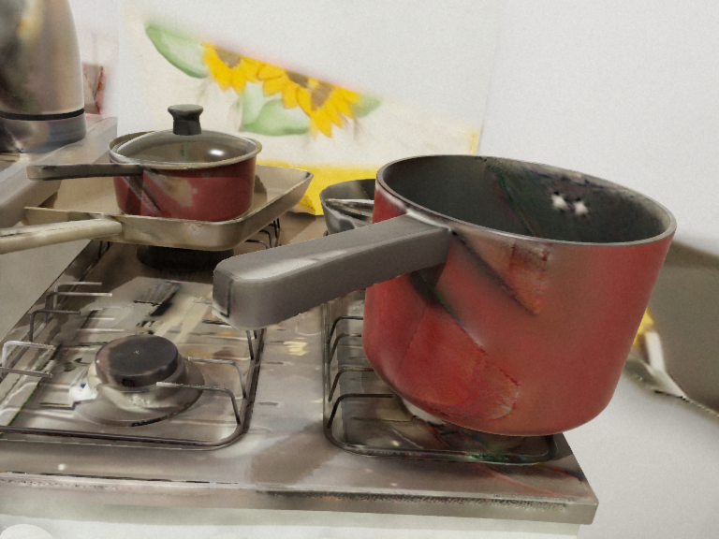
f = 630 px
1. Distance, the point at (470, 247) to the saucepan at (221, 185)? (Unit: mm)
About 400 millimetres
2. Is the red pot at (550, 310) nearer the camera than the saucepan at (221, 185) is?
Yep
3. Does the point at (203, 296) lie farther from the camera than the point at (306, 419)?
Yep
